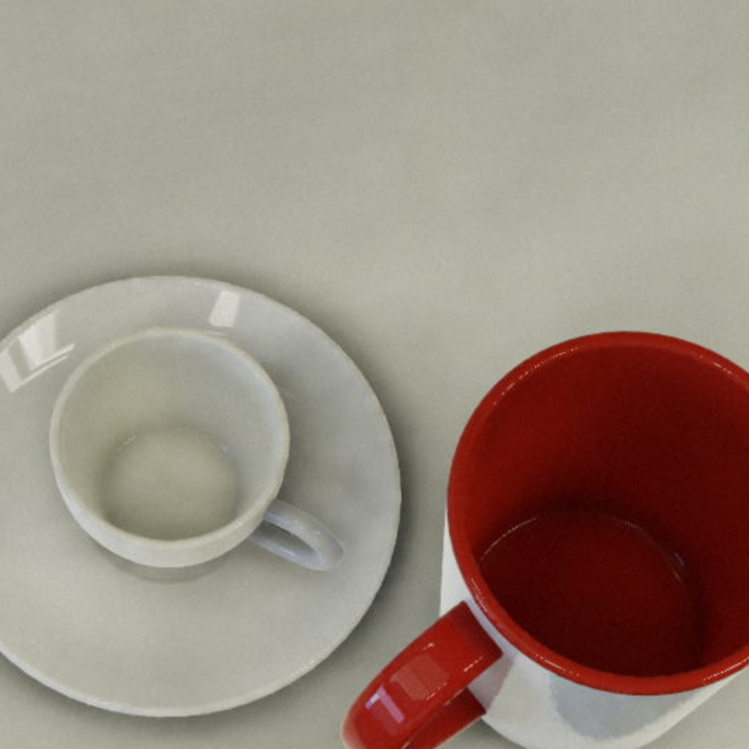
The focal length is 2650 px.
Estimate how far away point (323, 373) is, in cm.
75.0
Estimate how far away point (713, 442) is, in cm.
69.1
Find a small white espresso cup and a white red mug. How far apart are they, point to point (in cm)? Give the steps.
Small white espresso cup: at (133, 466), depth ≈ 73.9 cm
White red mug: at (582, 456), depth ≈ 72.3 cm
Gap in the image plane ≈ 12.5 cm
Depth gap = 73.9 - 72.3 = 1.6 cm
Straight-line distance = √(gap in the image plane² + depth gap²) = √(12.5² + 1.6²) = 12.6 cm
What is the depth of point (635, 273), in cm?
78.7
